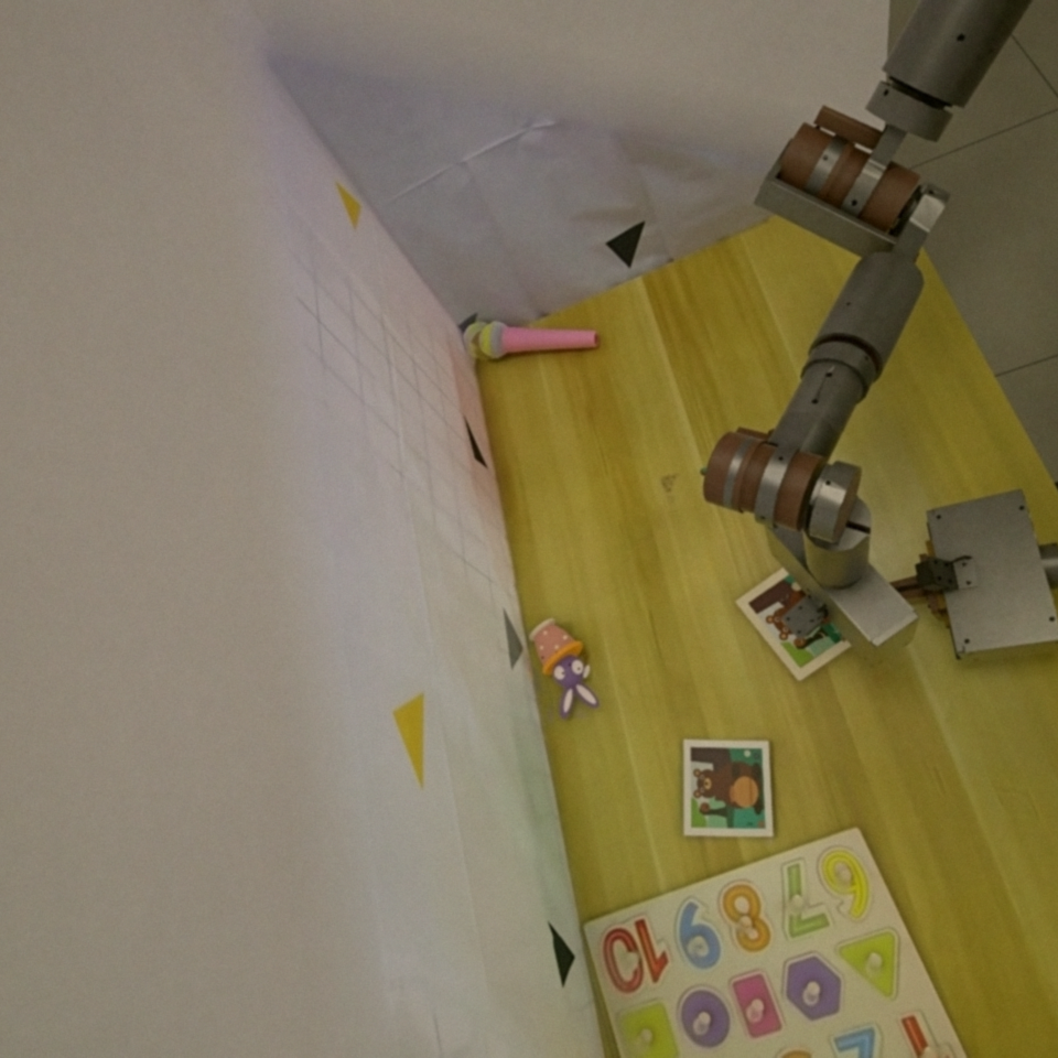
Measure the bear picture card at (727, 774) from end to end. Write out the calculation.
Actual size ≈ 9.3 cm
Edge pixels: (727, 740), (727, 836)
Size in the image = 836 − 740 = 96 px
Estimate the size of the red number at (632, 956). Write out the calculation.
Actual size ≈ 6.8 cm
Edge pixels: (602, 968), (666, 945)
Size in the image = √((666 − 602)² + (968 − 945)²) = 68 px
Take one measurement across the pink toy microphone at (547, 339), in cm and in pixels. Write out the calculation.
Actual size ≈ 16.5 cm
Edge pixels: (479, 339), (597, 339)
Size in the image = 597 − 479 = 118 px
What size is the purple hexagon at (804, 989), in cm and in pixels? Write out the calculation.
Actual size ≈ 5.3 cm
Edge pixels: (782, 989), (843, 989)
Size in the image = 843 − 782 = 61 px
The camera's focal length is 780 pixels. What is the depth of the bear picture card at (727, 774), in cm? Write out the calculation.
Depth = focal length × actual size ÷ size in the image = 780 × 9.3 ÷ 96 = 75.6 cm
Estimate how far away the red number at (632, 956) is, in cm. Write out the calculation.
Depth = focal length × actual size ÷ size in the image = 780 × 6.8 ÷ 68 = 78.0 cm
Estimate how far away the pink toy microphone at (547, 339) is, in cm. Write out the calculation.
Depth = focal length × actual size ÷ size in the image = 780 × 16.5 ÷ 118 = 109.1 cm
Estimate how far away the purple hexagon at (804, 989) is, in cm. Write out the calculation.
Depth = focal length × actual size ÷ size in the image = 780 × 5.3 ÷ 61 = 67.8 cm
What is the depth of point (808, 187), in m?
0.673
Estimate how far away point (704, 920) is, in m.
0.755
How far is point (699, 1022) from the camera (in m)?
0.725
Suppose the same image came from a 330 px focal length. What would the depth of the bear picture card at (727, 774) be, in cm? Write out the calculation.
Depth = focal length × actual size ÷ size in the image = 330 × 9.3 ÷ 96 = 32.0 cm
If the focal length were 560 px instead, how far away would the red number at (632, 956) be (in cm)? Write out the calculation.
Depth = focal length × actual size ÷ size in the image = 560 × 6.8 ÷ 68 = 56.0 cm
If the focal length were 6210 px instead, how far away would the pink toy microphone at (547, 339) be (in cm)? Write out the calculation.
Depth = focal length × actual size ÷ size in the image = 6210 × 16.5 ÷ 118 = 868.3 cm
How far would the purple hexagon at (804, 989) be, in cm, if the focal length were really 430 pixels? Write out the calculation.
Depth = focal length × actual size ÷ size in the image = 430 × 5.3 ÷ 61 = 37.4 cm
